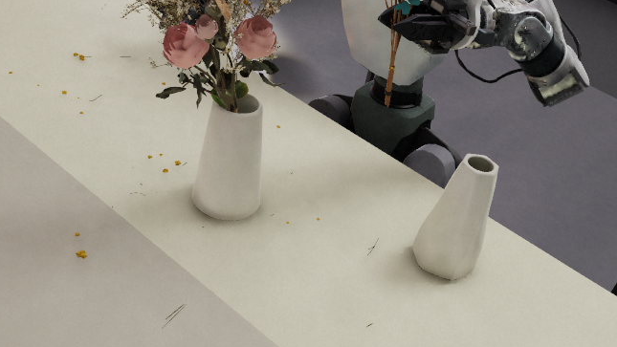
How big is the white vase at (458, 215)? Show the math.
Real size: about 15.2 cm
Edge pixels: (435, 276), (483, 155)
Apparent size = sqrt((483 - 435)^2 + (276 - 155)^2) = 130 px
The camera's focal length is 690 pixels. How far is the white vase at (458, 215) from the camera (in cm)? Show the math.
Depth = focal length * real size / apparent size = 690 * 15.2 / 130 = 80.7 cm
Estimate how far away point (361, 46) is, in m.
1.15
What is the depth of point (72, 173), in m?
0.83
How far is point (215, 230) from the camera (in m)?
0.81
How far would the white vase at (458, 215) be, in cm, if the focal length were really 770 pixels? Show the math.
Depth = focal length * real size / apparent size = 770 * 15.2 / 130 = 90.0 cm
